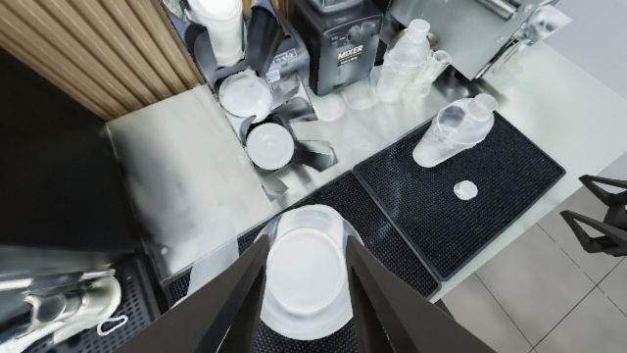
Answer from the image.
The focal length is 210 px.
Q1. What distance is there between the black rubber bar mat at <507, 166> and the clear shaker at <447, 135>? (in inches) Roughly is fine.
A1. 11

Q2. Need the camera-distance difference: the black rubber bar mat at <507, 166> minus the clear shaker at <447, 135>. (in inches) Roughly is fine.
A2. 5

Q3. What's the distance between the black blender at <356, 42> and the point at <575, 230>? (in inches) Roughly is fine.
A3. 22

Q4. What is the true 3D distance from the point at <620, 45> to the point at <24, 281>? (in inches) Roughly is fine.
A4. 63

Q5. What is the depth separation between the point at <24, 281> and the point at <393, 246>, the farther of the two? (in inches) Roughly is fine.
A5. 8

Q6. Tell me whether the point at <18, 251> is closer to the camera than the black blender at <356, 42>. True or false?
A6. True

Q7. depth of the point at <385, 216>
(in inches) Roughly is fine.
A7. 18

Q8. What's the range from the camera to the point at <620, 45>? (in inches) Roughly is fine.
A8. 29

